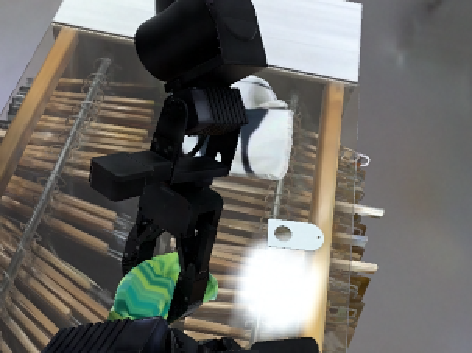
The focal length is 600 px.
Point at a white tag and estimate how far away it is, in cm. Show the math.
Position in the image: (302, 235)
Edges: (268, 232), (323, 238)
Span in pixels = √((323 - 268)² + (238 - 232)²) = 55 px
Real span ≈ 8.8 cm
Depth = focal length × real span / span in pixels = 600 × 8.8 / 55 = 96.0 cm
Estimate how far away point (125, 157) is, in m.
0.606
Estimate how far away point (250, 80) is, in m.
1.089
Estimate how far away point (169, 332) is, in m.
0.388
